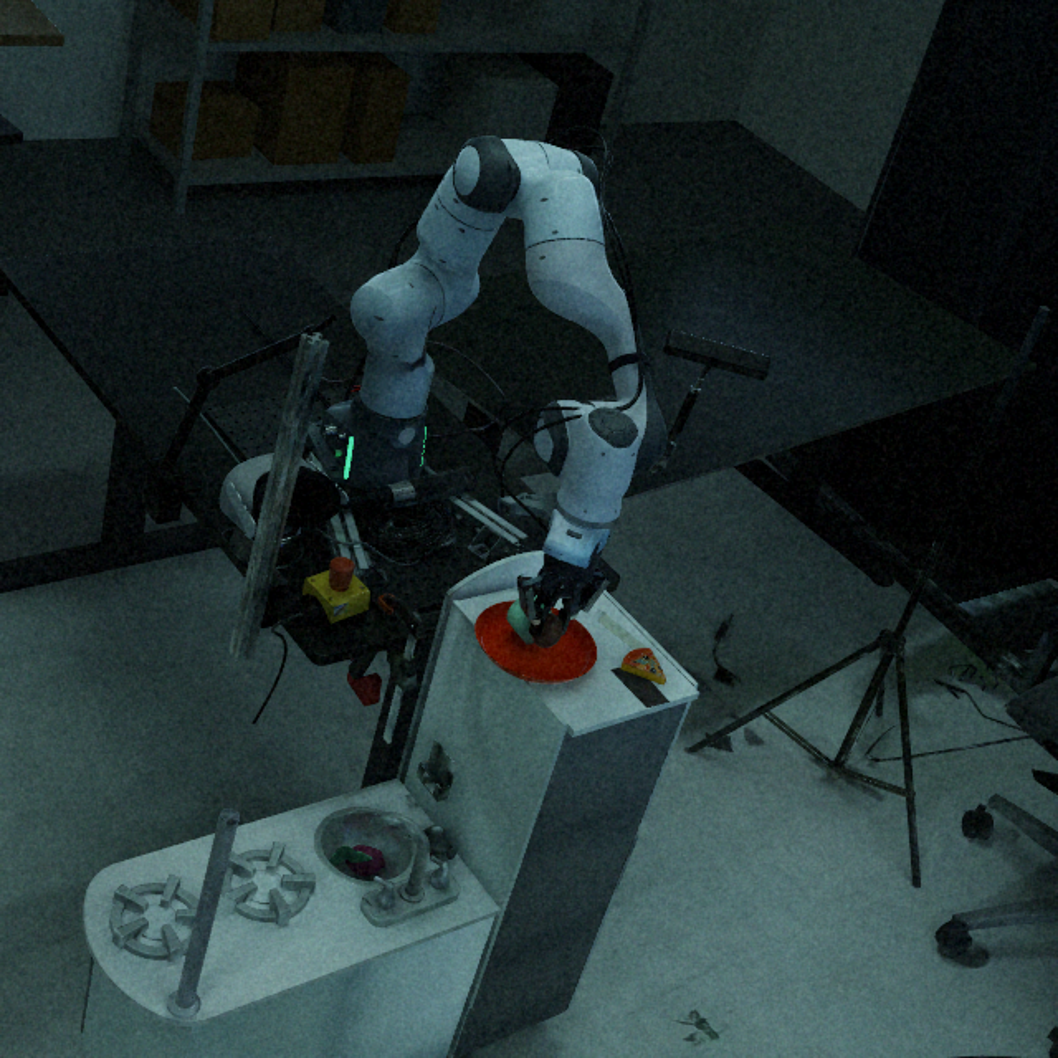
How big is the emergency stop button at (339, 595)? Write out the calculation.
True size ≈ 9.4 cm
Edge pixels: (307, 613), (361, 583)
Apparent size = sqrt((361 - 307)^2 + (613 - 583)^2) = 62 px
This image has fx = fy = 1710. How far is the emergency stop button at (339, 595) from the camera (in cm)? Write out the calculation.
Depth = focal length * true size / apparent size = 1710 * 9.4 / 62 = 259.3 cm
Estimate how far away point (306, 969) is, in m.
2.397
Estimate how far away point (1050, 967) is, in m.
3.413
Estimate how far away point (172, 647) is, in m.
3.552
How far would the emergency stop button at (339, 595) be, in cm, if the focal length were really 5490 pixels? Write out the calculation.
Depth = focal length * true size / apparent size = 5490 * 9.4 / 62 = 832.4 cm
